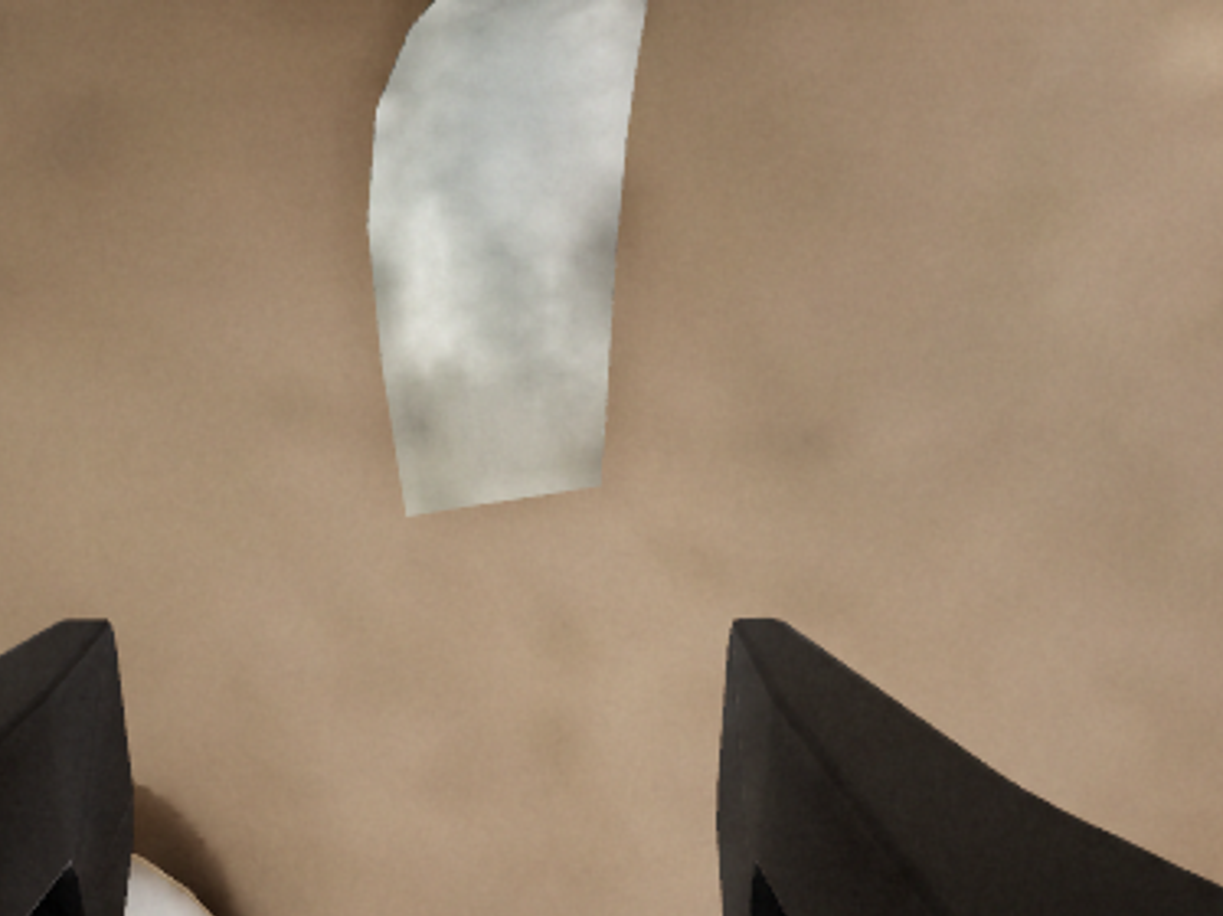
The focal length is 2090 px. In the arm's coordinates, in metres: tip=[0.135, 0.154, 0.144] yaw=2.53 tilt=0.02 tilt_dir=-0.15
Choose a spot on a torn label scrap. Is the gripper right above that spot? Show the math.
Torn label scrap: at (518, 132)
Where the gripper would land: (454, 277)
Offset right in the image: about 0.005 m
Offset up in the image: about 0.012 m
Image right, in the arm's axes = (cos(yaw), sin(yaw)) = (cos(2.53), sin(2.53)) = (-0.819, 0.574)
Image up, in the arm's axes = (-sin(yaw), cos(yaw)) = (-0.574, -0.819)
Move = offset right * image right + offset up * image up = 0.005 * (-0.819, 0.574) + 0.012 * (-0.574, -0.819) = (-0.011, -0.007) m
Goal = tip + move = (0.135, 0.154) + (-0.011, -0.007) = (0.124, 0.147) m
Length of the move = sqrt((-0.011)^2 + (-0.007)^2) = 0.013 m
Lined up (within 0.02 m)? 0.013 < 0.02, so yes
